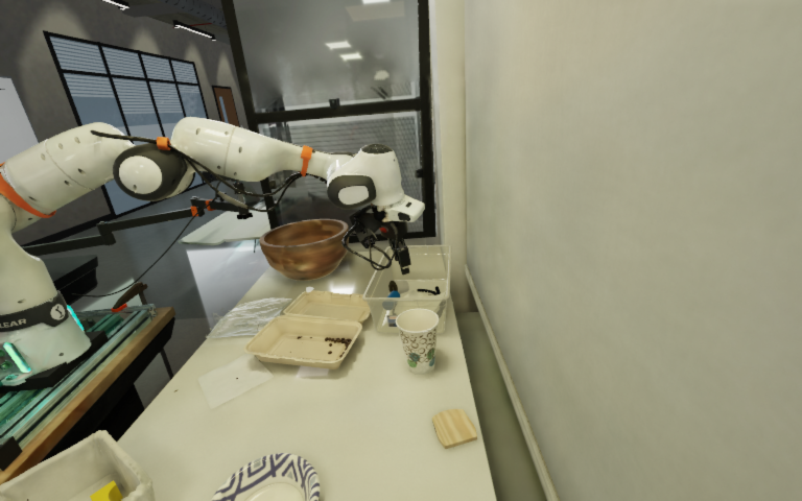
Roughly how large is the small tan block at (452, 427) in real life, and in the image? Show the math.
Real span ≈ 6.3 cm
Opposite edges: (436, 433), (470, 421)
Span in the image = √((470 − 436)² + (433 − 421)²) = 36 px
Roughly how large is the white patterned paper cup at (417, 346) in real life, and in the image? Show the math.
Real span ≈ 13.4 cm
Opposite edges: (417, 308), (417, 374)
Span in the image = 374 − 308 = 66 px
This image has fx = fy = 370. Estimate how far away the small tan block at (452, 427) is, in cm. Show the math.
Depth = focal length × real span / span in the image = 370 × 6.3 / 36 = 64.8 cm
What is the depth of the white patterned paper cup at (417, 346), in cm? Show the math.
Depth = focal length × real span / span in the image = 370 × 13.4 / 66 = 75.1 cm
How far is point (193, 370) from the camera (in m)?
0.836
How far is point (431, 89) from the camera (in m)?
1.272
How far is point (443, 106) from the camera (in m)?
1.065
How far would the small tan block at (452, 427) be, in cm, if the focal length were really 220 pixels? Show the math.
Depth = focal length × real span / span in the image = 220 × 6.3 / 36 = 38.5 cm
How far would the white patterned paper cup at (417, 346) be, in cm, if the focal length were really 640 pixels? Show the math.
Depth = focal length × real span / span in the image = 640 × 13.4 / 66 = 129.9 cm
